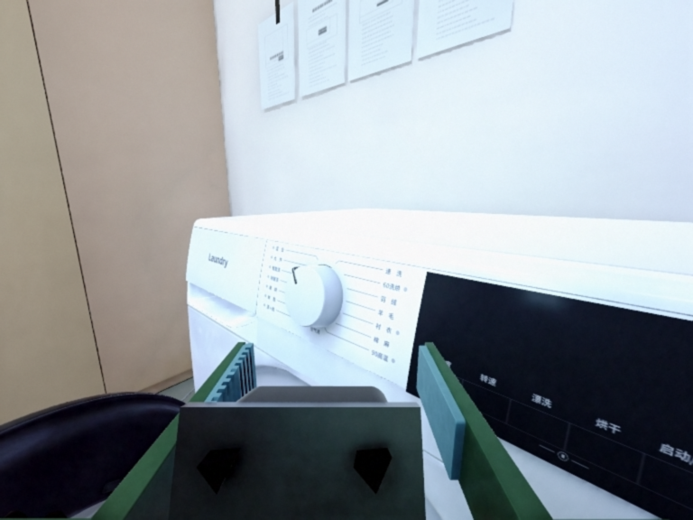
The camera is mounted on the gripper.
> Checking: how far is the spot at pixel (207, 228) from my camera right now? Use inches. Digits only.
16.4
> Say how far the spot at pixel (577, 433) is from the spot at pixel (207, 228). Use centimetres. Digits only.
43.7
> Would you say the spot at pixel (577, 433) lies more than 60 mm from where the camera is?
Yes
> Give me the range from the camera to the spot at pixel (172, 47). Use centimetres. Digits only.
116.6
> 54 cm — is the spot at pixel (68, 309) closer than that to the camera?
No
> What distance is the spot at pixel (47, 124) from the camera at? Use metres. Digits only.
0.936
